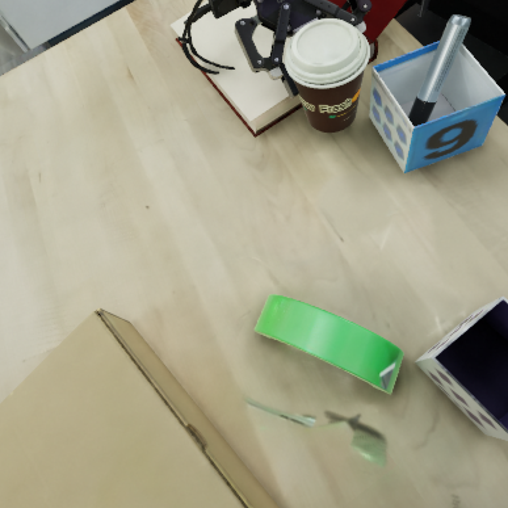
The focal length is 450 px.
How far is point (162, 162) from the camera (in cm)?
63.5
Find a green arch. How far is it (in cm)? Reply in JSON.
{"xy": [335, 335], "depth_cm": 40.8}
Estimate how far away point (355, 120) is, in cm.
57.7
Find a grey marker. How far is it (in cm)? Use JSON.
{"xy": [454, 26], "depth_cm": 45.8}
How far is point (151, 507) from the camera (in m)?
0.377
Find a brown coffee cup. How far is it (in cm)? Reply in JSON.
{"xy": [317, 100], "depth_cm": 50.4}
